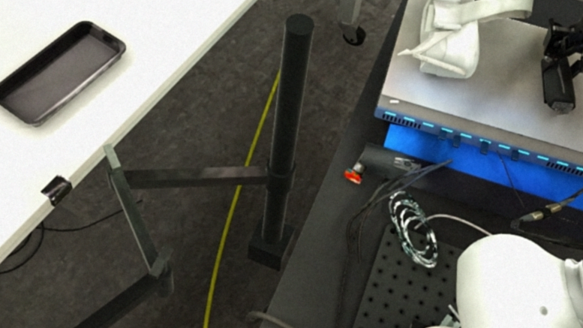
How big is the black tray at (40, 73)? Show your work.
Actual size ≈ 23.5 cm
Edges: (9, 112), (107, 31)
Size in the image = √((107 − 9)² + (112 − 31)²) = 127 px
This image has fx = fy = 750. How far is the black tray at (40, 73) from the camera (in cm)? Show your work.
Depth = focal length × actual size ÷ size in the image = 750 × 23.5 ÷ 127 = 138.8 cm
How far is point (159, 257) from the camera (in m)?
0.887
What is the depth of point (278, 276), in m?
1.984
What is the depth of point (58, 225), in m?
2.016
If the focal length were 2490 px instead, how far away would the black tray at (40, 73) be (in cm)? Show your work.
Depth = focal length × actual size ÷ size in the image = 2490 × 23.5 ÷ 127 = 460.7 cm
